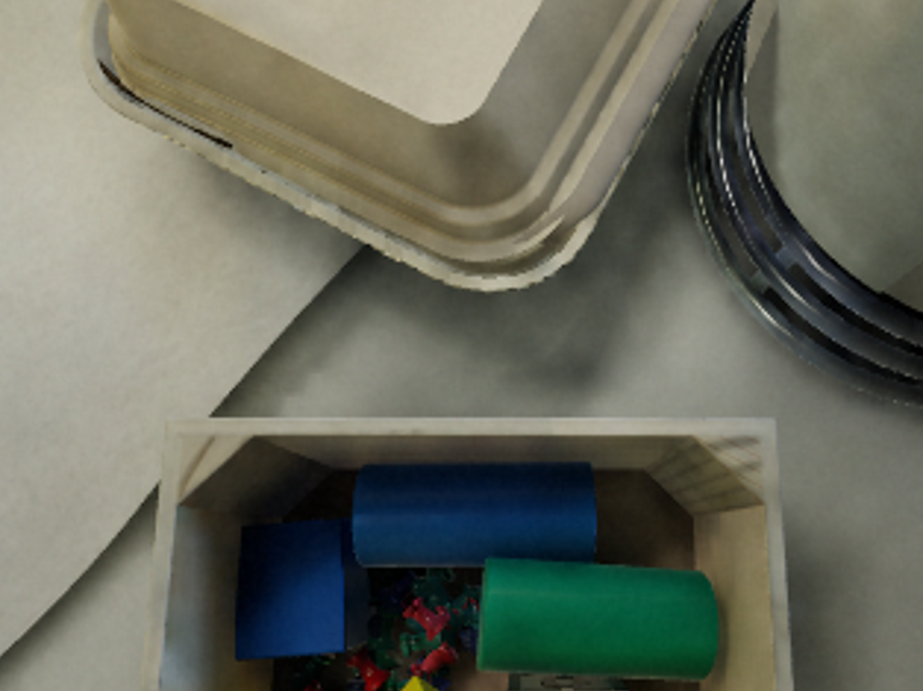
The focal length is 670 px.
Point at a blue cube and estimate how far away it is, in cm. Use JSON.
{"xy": [292, 563], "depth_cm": 16.6}
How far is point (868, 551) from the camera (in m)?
0.202
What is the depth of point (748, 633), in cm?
14.9
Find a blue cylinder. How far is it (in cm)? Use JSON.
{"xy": [465, 501], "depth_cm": 16.6}
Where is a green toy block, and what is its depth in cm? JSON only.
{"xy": [659, 613], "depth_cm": 15.9}
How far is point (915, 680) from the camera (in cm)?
19.6
